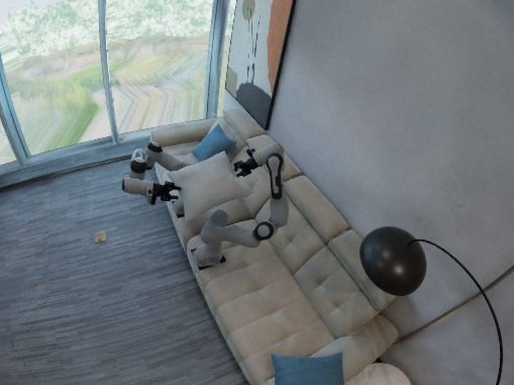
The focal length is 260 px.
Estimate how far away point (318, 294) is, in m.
1.627
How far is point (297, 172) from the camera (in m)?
2.089
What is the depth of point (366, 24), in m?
1.229
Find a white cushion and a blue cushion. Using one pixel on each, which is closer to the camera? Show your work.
White cushion: pixel (217, 179), depth ≈ 145.6 cm
Blue cushion: pixel (310, 377), depth ≈ 106.2 cm
Depths: 106.2 < 145.6
Answer: blue cushion
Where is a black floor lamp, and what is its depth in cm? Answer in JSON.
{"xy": [385, 265], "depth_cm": 98.0}
